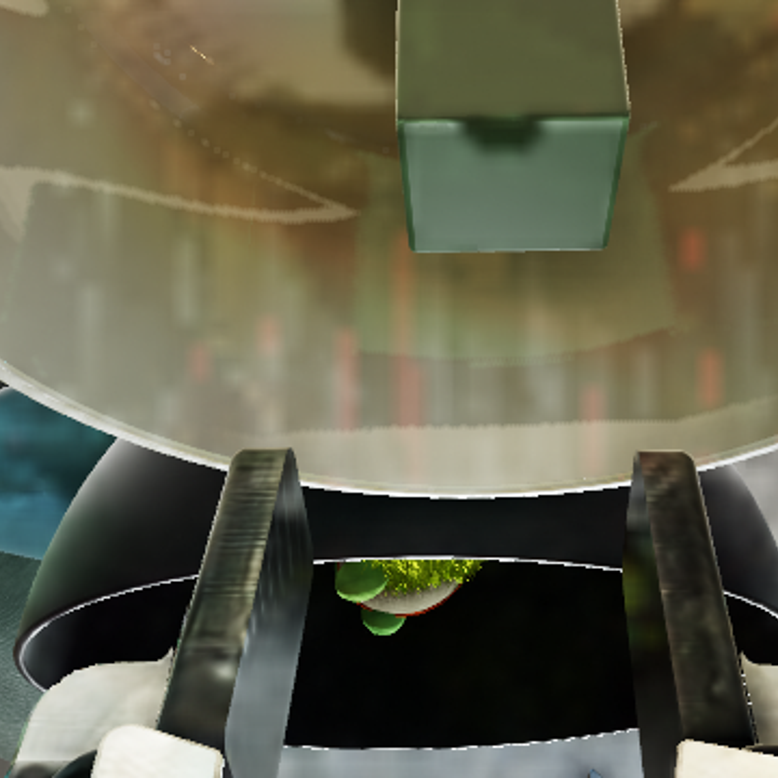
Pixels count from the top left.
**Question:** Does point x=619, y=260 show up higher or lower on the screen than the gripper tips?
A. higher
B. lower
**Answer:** A

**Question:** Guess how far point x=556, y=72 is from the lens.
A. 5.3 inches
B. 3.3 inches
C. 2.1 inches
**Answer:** A

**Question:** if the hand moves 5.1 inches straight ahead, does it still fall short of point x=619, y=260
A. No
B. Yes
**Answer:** A

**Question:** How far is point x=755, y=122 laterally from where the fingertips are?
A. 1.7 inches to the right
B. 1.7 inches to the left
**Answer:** A

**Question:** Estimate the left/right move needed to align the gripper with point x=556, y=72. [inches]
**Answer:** 0.4 inches to the right

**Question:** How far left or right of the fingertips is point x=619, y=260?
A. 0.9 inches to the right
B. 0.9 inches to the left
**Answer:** A

